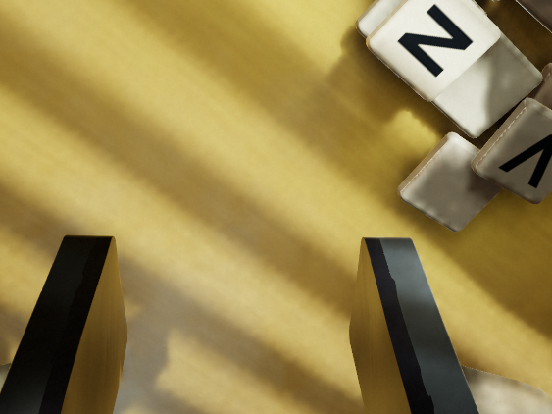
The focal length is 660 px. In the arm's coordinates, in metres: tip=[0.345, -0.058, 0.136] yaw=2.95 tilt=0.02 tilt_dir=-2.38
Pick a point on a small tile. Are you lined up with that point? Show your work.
Small tile: pixel (454, 200)
Spot straight below the gripper: (235, 142)
Offset right in the image ~ 0.050 m
Offset up in the image ~ -0.013 m
Image right, in the arm's axes = (cos(yaw), sin(yaw)) = (cos(2.95), sin(2.95)) = (-0.982, 0.190)
Image up, in the arm's axes = (-sin(yaw), cos(yaw)) = (-0.190, -0.982)
Move = offset right * image right + offset up * image up = 0.050 * (-0.982, 0.190) + (-0.013) * (-0.190, -0.982) = (-0.047, 0.022) m
New position = tip + move = (0.345, -0.058) + (-0.047, 0.022) = (0.298, -0.036) m
Length of the move = sqrt((-0.047)**2 + 0.022**2) = 0.052 m
Lined up (within 0.02 m)? 0.052 >= 0.02, so no
